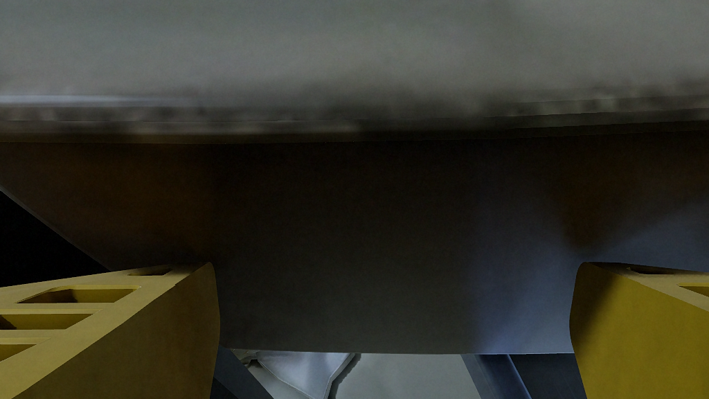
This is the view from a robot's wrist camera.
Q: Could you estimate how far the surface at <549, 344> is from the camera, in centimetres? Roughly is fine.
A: 16 cm
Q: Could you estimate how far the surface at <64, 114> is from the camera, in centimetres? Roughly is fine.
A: 6 cm
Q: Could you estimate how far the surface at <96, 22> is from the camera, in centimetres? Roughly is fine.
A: 7 cm
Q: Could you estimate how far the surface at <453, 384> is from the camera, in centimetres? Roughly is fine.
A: 88 cm
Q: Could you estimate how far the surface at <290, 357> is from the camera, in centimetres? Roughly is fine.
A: 90 cm
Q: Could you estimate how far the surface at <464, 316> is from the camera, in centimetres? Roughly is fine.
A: 13 cm
